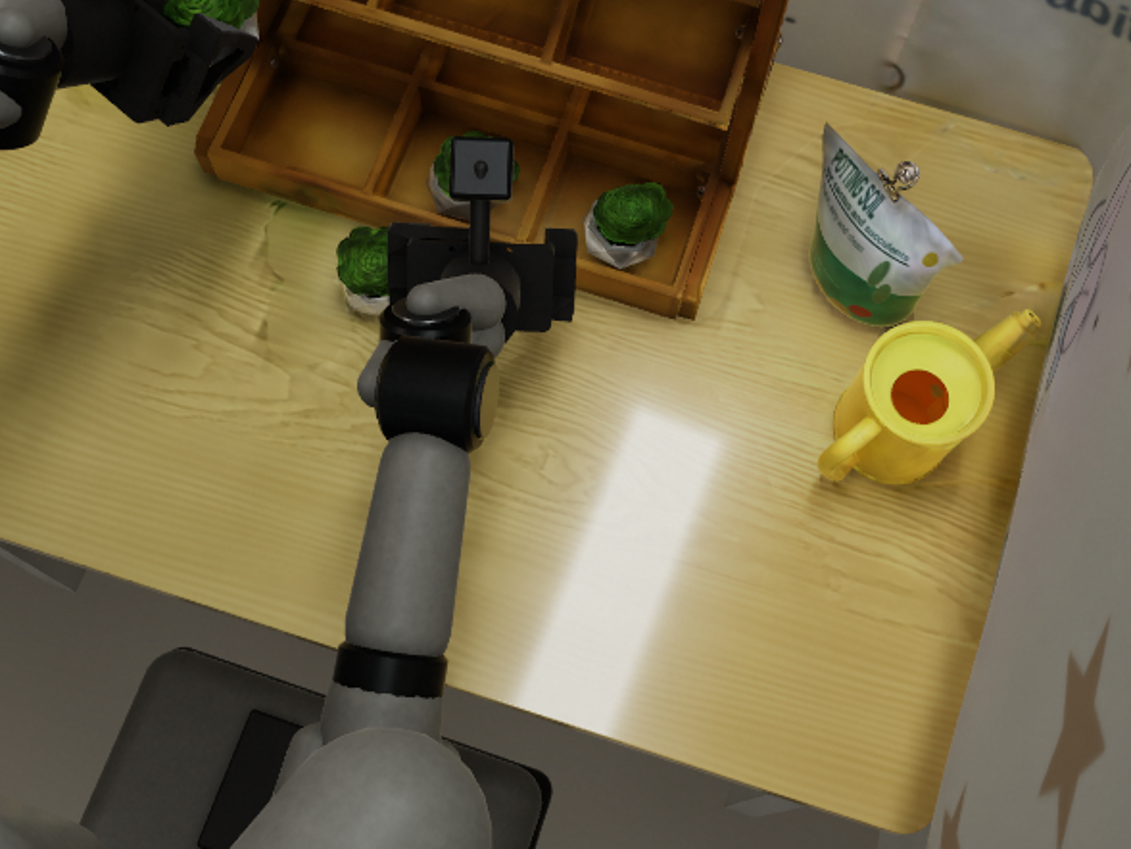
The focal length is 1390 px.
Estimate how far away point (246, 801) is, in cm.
149.4
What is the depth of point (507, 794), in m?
1.514
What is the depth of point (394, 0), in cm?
102.9
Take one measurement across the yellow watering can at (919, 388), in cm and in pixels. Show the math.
Actual size ≈ 9.3 cm
Edges: (868, 355), (978, 426)
Size in pixels = √((978 - 868)² + (426 - 355)²) = 131 px
